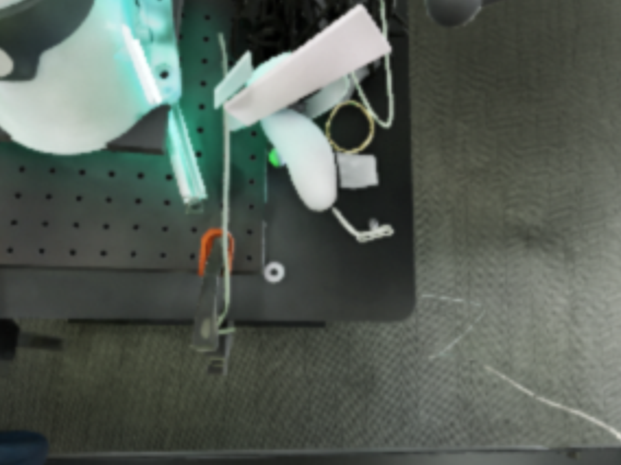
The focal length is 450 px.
farther from camera: the surface at (444, 108) than the white curved gadget at (307, 145)? (Y/N)
Y.

From where the camera stands, is the small light-grey square at (359, 175) or the surface at (132, 343) closer?
The small light-grey square at (359, 175).

Depth estimate for the surface at (525, 404), please.
About 114.4 centimeters.

